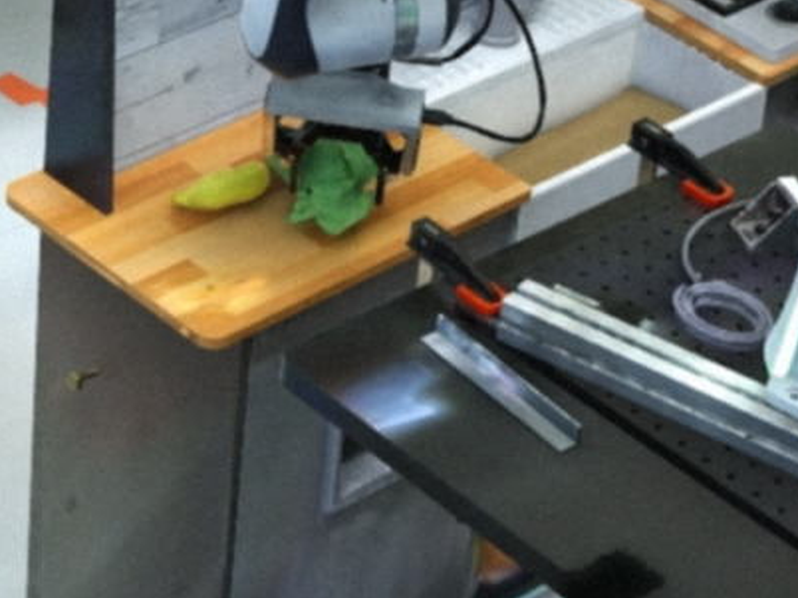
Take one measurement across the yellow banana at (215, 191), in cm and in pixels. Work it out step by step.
True span ≈ 9.5 cm
Edge pixels: (172, 204), (269, 175)
Apparent span = √((269 − 172)² + (204 − 175)²) = 101 px
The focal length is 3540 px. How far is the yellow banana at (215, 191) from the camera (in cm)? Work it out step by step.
Distance = focal length × true span / apparent span = 3540 × 9.5 / 101 = 333.0 cm
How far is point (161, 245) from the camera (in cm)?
313.1
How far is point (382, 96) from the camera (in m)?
3.007
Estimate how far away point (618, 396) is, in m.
2.755
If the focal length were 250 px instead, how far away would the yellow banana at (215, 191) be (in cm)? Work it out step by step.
Distance = focal length × true span / apparent span = 250 × 9.5 / 101 = 23.5 cm
